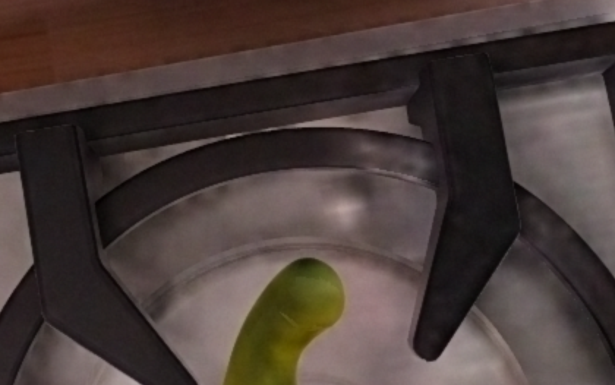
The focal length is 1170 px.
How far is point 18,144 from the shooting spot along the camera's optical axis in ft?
0.579

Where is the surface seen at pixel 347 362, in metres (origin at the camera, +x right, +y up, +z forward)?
(0.006, -0.027, 0.187)

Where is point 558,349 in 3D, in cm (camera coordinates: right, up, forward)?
(4.2, -2.6, 19.6)

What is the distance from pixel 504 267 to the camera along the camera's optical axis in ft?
0.648

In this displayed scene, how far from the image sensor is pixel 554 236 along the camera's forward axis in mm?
184

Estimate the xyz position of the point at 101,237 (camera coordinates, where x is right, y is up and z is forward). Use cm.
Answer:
(-3.2, -0.7, 18.0)

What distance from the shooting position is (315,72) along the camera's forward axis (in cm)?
18.8

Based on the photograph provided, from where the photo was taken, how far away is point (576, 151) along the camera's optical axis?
20.1 centimetres

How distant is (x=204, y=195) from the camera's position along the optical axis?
19.7 centimetres

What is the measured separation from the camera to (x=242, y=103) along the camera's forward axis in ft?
0.613

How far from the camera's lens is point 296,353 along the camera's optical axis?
4.20 inches

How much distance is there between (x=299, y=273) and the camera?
0.104 metres
